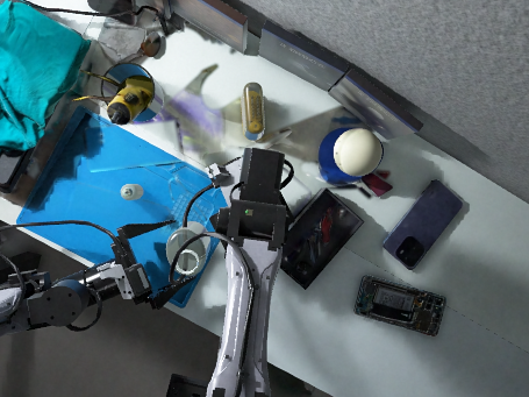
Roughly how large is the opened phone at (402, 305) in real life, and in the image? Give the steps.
True size ≈ 16.1 cm
Opposite edges: (358, 293), (442, 317)
Size in pixels = √((442 - 358)² + (317 - 293)²) = 87 px
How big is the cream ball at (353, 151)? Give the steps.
True size ≈ 7.9 cm
Opposite edges: (333, 151), (382, 151)
Size in pixels = 382 - 333 = 49 px
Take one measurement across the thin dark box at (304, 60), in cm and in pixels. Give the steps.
True size ≈ 13.2 cm
Opposite edges: (261, 36), (338, 79)
Size in pixels = √((338 - 261)² + (79 - 36)²) = 88 px
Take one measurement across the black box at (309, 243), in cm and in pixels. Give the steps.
True size ≈ 15.9 cm
Opposite edges: (285, 272), (344, 203)
Size in pixels = √((344 - 285)² + (272 - 203)²) = 91 px
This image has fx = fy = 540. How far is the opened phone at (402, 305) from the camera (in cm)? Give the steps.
Distance from the camera = focal length × true size / size in pixels = 540 × 16.1 / 87 = 99.9 cm
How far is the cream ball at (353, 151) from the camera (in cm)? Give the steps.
Distance from the camera = focal length × true size / size in pixels = 540 × 7.9 / 49 = 87.1 cm
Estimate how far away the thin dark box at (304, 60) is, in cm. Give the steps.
Distance from the camera = focal length × true size / size in pixels = 540 × 13.2 / 88 = 81.0 cm
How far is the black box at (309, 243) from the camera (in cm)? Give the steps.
Distance from the camera = focal length × true size / size in pixels = 540 × 15.9 / 91 = 94.4 cm
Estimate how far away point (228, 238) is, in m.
0.611
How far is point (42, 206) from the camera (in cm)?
91.4
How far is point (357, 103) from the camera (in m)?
0.866
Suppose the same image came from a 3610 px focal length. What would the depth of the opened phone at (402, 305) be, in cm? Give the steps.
Distance from the camera = focal length × true size / size in pixels = 3610 × 16.1 / 87 = 668.1 cm
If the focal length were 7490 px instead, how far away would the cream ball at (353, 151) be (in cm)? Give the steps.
Distance from the camera = focal length × true size / size in pixels = 7490 × 7.9 / 49 = 1207.6 cm
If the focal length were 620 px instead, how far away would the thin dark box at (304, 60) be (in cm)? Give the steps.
Distance from the camera = focal length × true size / size in pixels = 620 × 13.2 / 88 = 93.0 cm
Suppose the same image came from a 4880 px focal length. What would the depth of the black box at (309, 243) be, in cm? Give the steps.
Distance from the camera = focal length × true size / size in pixels = 4880 × 15.9 / 91 = 852.7 cm
